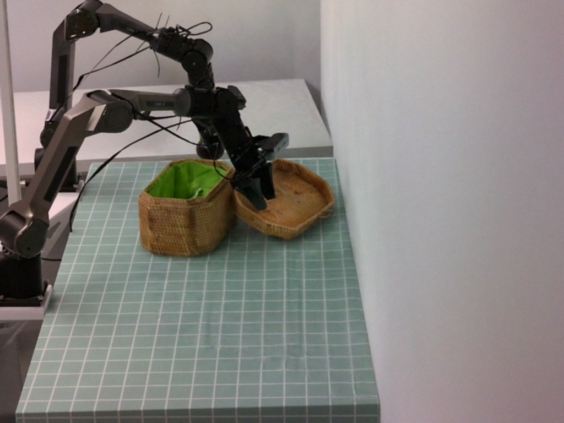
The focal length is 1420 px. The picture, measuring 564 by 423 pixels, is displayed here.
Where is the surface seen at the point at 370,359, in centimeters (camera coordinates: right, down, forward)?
(15.5, 25.9, 249.0)

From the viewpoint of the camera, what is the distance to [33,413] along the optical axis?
2.342 metres

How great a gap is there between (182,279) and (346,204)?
46.7 centimetres

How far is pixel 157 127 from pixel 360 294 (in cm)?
113.1

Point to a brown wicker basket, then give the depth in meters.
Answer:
(185, 223), 2.881 meters

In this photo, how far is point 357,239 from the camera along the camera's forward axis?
2.778m

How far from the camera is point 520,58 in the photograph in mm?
1053

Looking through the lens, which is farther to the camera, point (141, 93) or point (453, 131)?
point (141, 93)

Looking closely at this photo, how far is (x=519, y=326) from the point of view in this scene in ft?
3.559

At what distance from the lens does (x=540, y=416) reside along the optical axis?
1.013m

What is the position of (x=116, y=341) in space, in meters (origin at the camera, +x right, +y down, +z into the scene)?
(-0.299, 0.235, 2.572)

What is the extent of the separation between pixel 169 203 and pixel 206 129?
39.0cm

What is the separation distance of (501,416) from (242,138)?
1.721 metres

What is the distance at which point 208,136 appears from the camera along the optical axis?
3.140 m

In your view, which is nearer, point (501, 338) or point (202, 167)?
point (501, 338)

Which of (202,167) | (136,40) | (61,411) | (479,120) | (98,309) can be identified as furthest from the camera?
(136,40)

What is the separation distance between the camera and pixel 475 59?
49.93 inches

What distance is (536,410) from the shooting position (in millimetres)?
1026
